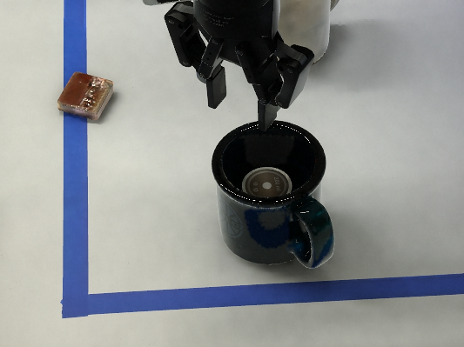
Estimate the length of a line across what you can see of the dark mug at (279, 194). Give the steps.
Physical span ~ 9.7 cm
Edge pixels: (216, 202), (321, 190)
Span in pixels = sqrt((321 - 216)**2 + (202 - 190)**2) = 106 px
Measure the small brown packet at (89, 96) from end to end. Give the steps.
Physical span ~ 4.6 cm
Edge pixels: (63, 89), (107, 101)
Span in pixels = sqrt((107 - 63)**2 + (101 - 89)**2) = 46 px
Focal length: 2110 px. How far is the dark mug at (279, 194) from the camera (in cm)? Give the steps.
Distance from the camera = focal length * physical span / span in pixels = 2110 * 9.7 / 106 = 193.1 cm
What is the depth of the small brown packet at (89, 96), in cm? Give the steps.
Distance from the camera = focal length * physical span / span in pixels = 2110 * 4.6 / 46 = 211.0 cm
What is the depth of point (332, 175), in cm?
203.0
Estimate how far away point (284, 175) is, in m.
1.95
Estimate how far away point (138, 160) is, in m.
2.05
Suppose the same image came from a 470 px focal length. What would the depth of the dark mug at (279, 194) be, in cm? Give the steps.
Distance from the camera = focal length * physical span / span in pixels = 470 * 9.7 / 106 = 43.0 cm
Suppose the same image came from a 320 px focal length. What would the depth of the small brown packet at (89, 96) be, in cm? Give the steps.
Distance from the camera = focal length * physical span / span in pixels = 320 * 4.6 / 46 = 32.0 cm
